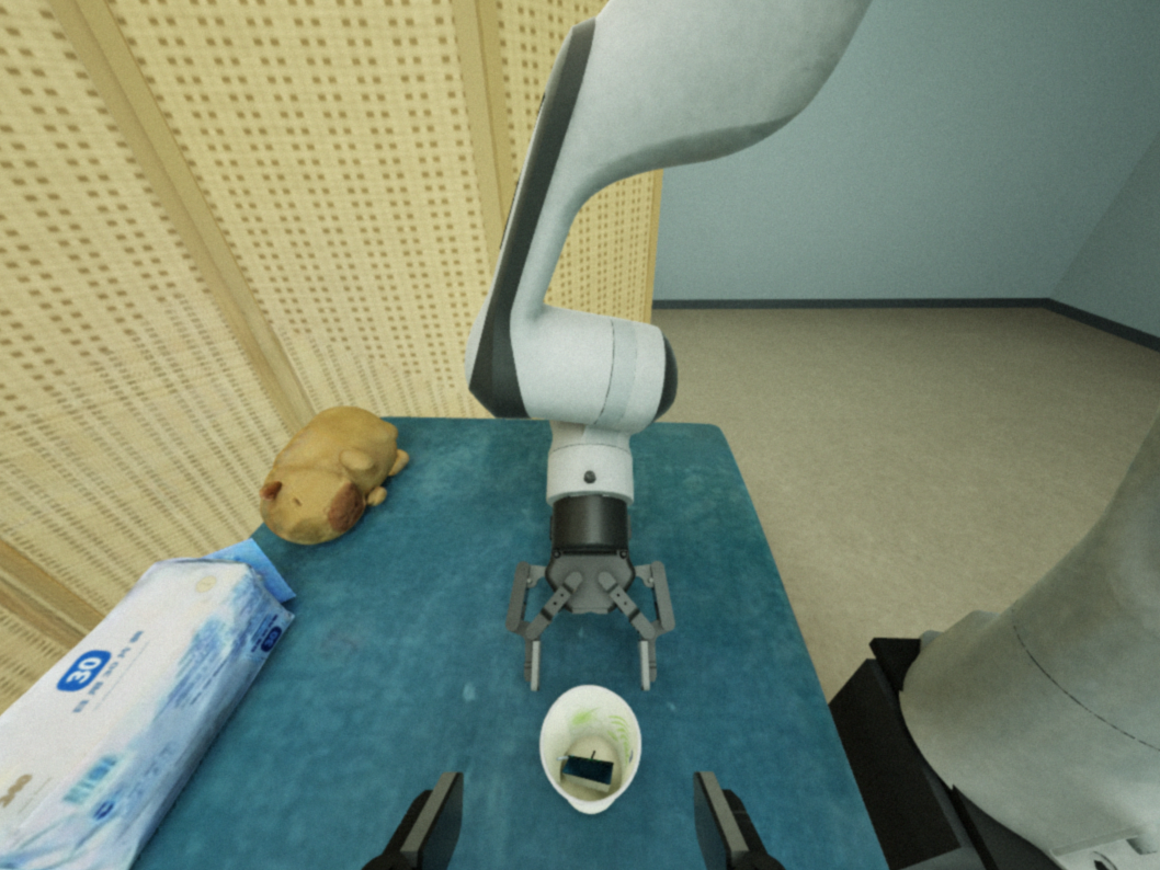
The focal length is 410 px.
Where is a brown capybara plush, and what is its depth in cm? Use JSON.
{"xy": [294, 506], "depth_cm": 48.4}
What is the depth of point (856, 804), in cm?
32.7
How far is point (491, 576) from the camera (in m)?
0.498
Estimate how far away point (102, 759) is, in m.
0.282
